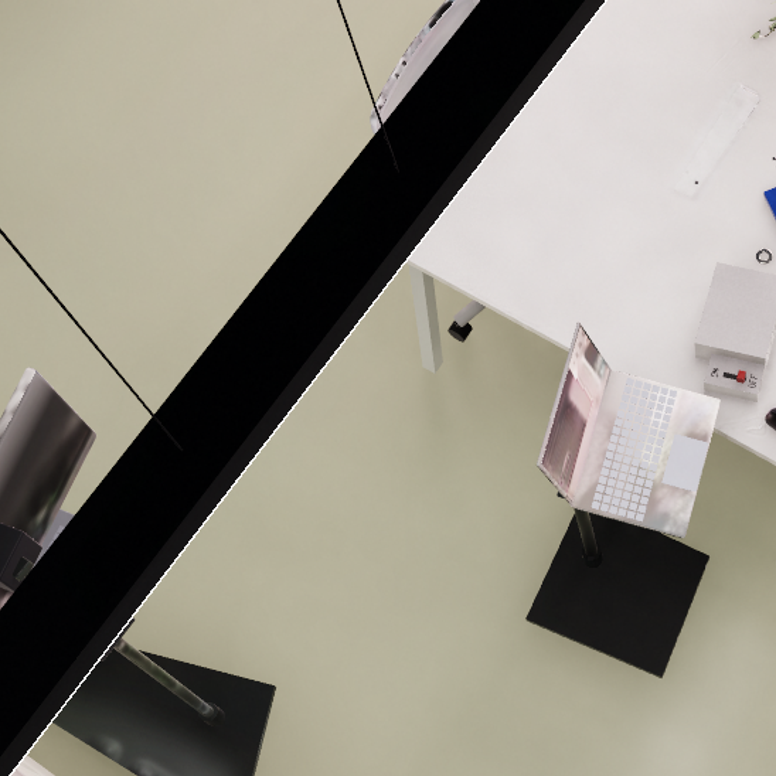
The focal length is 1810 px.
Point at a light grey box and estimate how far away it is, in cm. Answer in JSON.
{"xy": [737, 300], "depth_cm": 390.6}
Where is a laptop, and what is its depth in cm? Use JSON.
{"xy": [660, 431], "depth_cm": 373.5}
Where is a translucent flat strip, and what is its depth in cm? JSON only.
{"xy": [705, 162], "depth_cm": 409.9}
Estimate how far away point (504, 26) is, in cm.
209.8
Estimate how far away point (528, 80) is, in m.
2.088
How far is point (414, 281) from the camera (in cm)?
443.1
